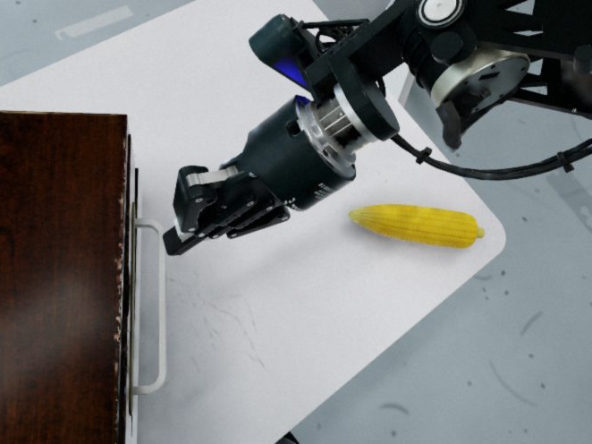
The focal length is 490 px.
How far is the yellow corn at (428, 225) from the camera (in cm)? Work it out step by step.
Real size: about 19.7 cm
Edges: (347, 214), (484, 233)
Size in pixels = sqrt((484 - 347)^2 + (233 - 214)^2) = 138 px
Distance from the camera = focal length * real size / size in pixels = 490 * 19.7 / 138 = 69.9 cm
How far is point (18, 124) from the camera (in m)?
0.449
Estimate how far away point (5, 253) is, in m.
0.409
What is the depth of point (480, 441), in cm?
135.6
